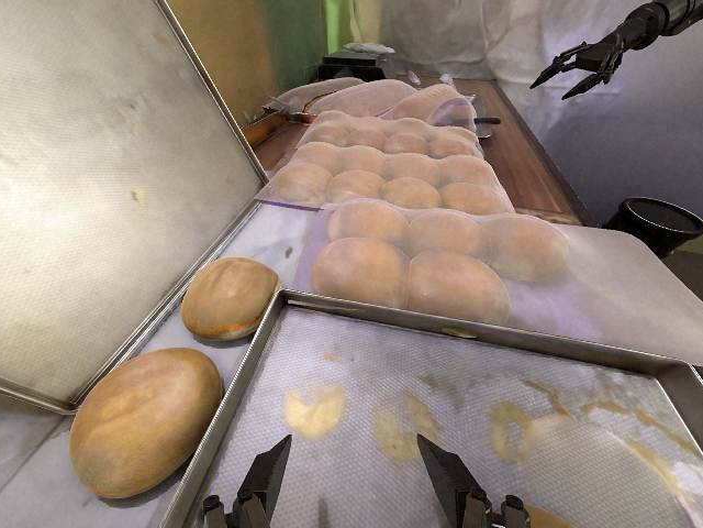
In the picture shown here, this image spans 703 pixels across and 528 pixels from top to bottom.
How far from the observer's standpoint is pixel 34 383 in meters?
0.21

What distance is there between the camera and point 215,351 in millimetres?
285

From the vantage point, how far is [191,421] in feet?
0.70

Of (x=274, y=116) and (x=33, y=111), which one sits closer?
(x=33, y=111)

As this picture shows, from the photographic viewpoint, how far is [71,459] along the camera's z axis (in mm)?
188

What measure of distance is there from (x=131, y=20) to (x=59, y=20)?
8.9cm

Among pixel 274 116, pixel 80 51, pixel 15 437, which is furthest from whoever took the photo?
pixel 274 116

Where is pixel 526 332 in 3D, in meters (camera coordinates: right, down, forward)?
(0.193, 0.076, 0.288)

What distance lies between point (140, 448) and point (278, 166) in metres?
0.56

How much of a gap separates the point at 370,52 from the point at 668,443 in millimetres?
1465

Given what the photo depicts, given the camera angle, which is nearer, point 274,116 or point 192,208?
point 192,208

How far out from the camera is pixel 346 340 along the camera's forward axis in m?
0.30

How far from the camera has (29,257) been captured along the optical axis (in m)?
0.22

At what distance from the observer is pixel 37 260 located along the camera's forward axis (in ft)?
0.72

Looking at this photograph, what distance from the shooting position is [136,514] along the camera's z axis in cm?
19.2

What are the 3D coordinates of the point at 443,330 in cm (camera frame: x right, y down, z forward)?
(11.0, 8.1, 31.2)

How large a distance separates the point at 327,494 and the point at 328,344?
13.2 cm
